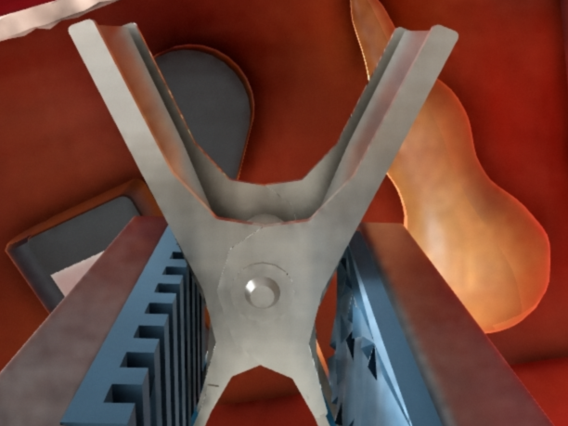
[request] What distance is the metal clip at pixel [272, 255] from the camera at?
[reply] 57 mm.
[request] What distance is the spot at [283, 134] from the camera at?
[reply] 222 mm.
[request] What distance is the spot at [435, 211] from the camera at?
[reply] 195 mm.
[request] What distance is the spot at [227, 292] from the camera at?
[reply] 58 mm.
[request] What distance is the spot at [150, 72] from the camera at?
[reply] 67 mm.
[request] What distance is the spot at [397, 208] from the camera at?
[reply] 232 mm.
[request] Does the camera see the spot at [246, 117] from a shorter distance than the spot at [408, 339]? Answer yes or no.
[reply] No.
